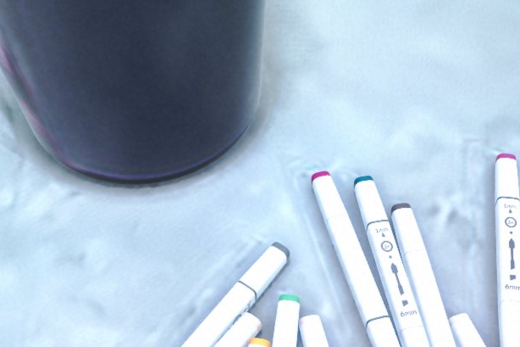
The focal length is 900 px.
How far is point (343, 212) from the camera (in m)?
0.58
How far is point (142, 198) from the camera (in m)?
0.61
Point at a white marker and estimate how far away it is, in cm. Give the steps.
Pixel: (378, 318)
Opposite edges: (345, 275), (369, 266)
Apparent span = sqrt((369 - 345)^2 + (275 - 266)^2) = 26 px
Physical span: about 1.6 cm
Depth = focal length * physical span / apparent span = 900 * 1.6 / 26 = 55.4 cm
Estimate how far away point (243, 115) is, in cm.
61.7
